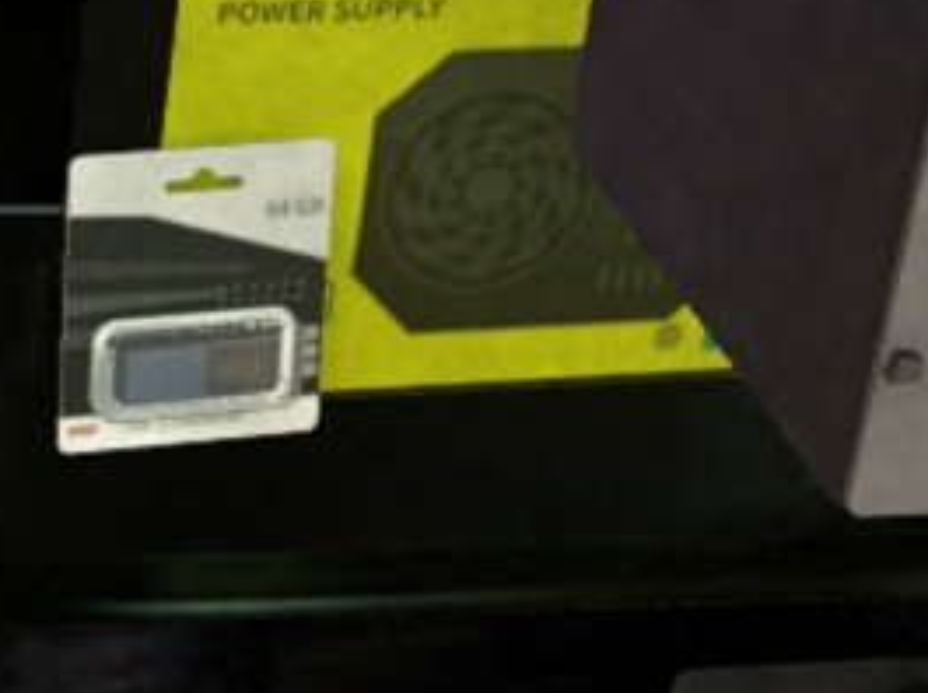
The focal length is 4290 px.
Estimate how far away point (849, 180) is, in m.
0.816
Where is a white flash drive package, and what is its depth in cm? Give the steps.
Pixel: (246, 320)
Edge pixels: (197, 147), (197, 441)
Apparent size = 441 − 147 = 294 px
Physical size ≈ 11.0 cm
Distance = focal length × physical size / apparent size = 4290 × 11.0 / 294 = 160.5 cm
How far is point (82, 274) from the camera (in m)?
1.509
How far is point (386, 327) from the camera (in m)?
1.570
